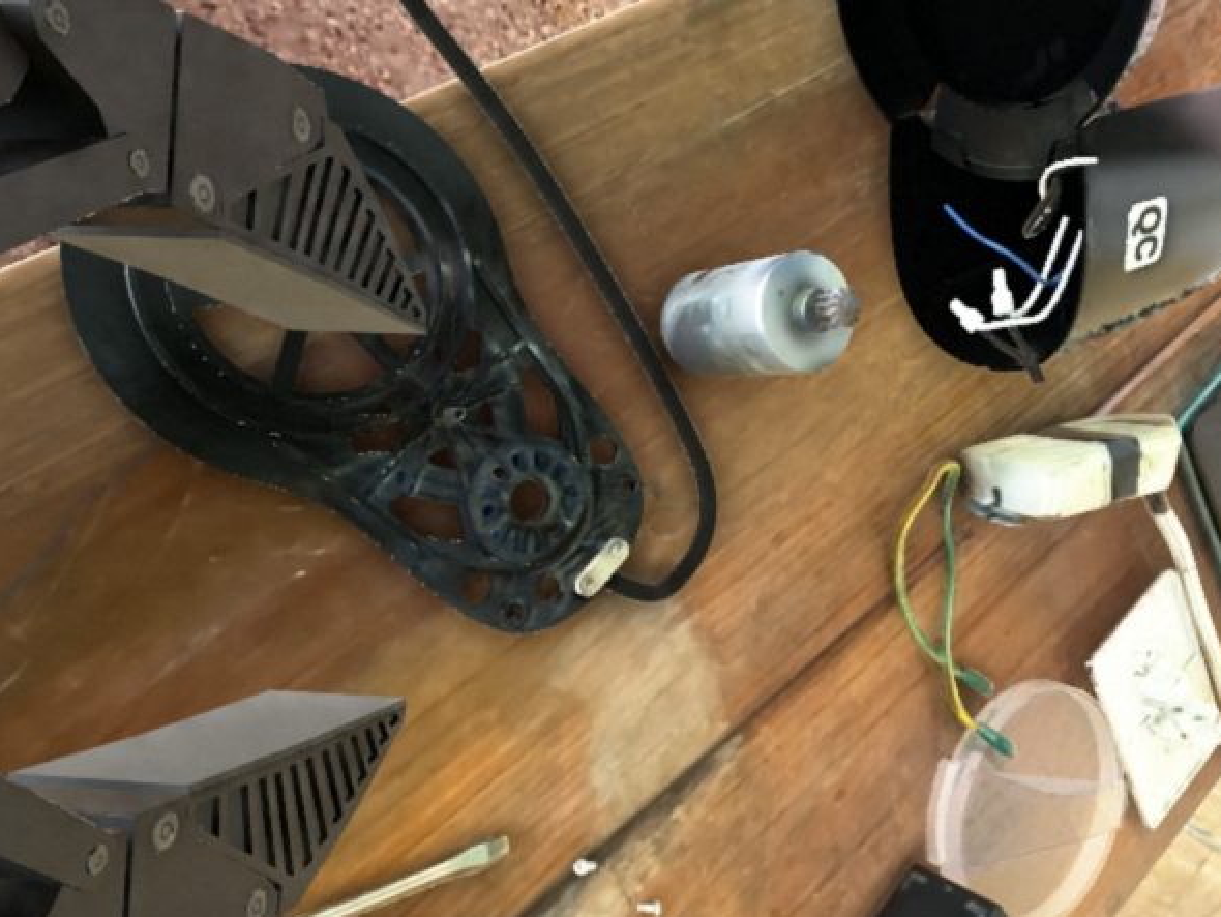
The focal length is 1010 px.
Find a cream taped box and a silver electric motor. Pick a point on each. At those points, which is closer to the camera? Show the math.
Cream taped box: pixel (1091, 446), depth ≈ 40.4 cm
Silver electric motor: pixel (758, 334), depth ≈ 29.1 cm
Comparison: 29.1 < 40.4
Closer to the camera: silver electric motor
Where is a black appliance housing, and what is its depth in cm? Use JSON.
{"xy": [975, 189], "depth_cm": 41.6}
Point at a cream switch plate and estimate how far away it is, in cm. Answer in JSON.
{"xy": [1174, 729], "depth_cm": 50.0}
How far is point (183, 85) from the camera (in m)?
0.12
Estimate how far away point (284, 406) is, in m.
0.27
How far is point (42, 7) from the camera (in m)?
0.10
